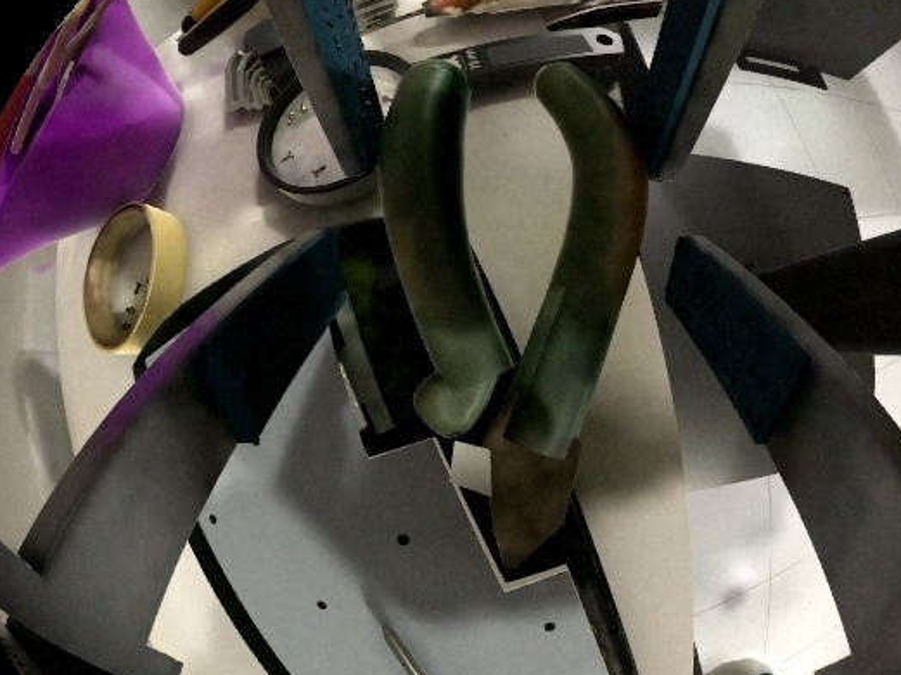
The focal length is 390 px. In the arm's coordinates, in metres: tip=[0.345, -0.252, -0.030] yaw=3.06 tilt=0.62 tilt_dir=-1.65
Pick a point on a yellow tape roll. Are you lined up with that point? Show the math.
Yellow tape roll: pixel (166, 277)
Spot straight below the gripper: (504, 298)
Gap right in the image ≈ -0.169 m
Gap up in the image ≈ 0.016 m
Image right, in the arm's axes = (cos(yaw), sin(yaw)) = (cos(3.06), sin(3.06)) = (-0.997, 0.082)
Image up, in the arm's axes = (-sin(yaw), cos(yaw)) = (-0.082, -0.997)
Move = gap right * image right + gap up * image up = -0.169 * (-0.997, 0.082) + 0.016 * (-0.082, -0.997) = (0.167, -0.030) m
Goal = tip + move = (0.345, -0.252) + (0.167, -0.030) = (0.512, -0.282) m
Length of the move = sqrt(0.167^2 + (-0.030)^2) = 0.170 m
Lined up (within 0.02 m)? 0.170 >= 0.02, so no
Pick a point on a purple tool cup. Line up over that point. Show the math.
Purple tool cup: pixel (108, 172)
Spot straight below the gripper: (504, 298)
Gap right in the image ≈ -0.189 m
Gap up in the image ≈ 0.067 m
Image right, in the arm's axes = (cos(yaw), sin(yaw)) = (cos(3.06), sin(3.06)) = (-0.997, 0.082)
Image up, in the arm's axes = (-sin(yaw), cos(yaw)) = (-0.082, -0.997)
Move = gap right * image right + gap up * image up = -0.189 * (-0.997, 0.082) + 0.067 * (-0.082, -0.997) = (0.183, -0.082) m
Goal = tip + move = (0.345, -0.252) + (0.183, -0.082) = (0.528, -0.334) m
Length of the move = sqrt(0.183^2 + (-0.082)^2) = 0.201 m
Lined up already (within 0.02 m)? 0.201 >= 0.02, so no
